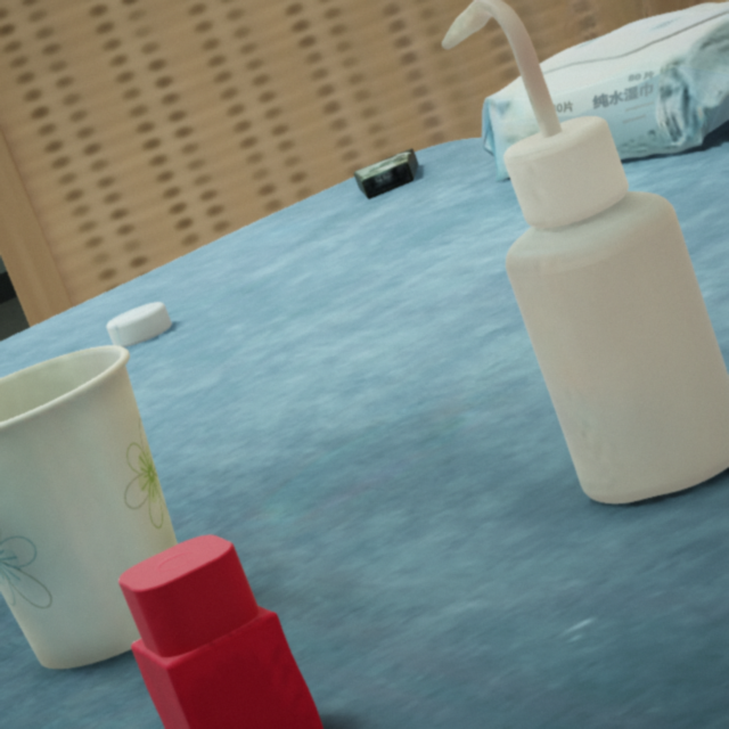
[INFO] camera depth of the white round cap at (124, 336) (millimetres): 1196
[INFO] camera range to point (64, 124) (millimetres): 1592
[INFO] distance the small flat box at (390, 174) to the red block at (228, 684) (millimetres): 809
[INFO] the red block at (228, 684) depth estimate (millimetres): 582
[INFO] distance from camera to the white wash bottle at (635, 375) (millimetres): 668
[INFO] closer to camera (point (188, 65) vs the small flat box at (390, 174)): small flat box at (390, 174)
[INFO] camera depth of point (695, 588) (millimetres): 604
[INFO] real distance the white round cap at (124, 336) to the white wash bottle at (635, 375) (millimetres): 565
